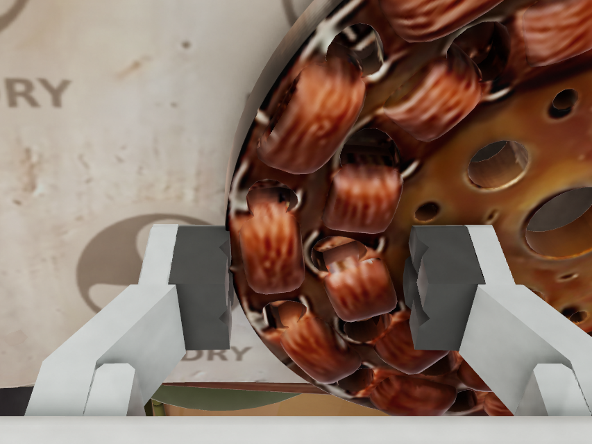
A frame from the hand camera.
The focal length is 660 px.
depth of the surface at <497, 229>: 0.127 m
depth to the surface at <398, 105>: 0.104 m
spatial distance the surface at <123, 196> to the surface at <407, 96>: 0.073 m
the surface at <497, 229> / the surface at <436, 372> distance: 0.046 m
the surface at <407, 96> camera distance: 0.102 m
the surface at <436, 372>/the surface at <590, 93> farther from lens: The surface at <436, 372>
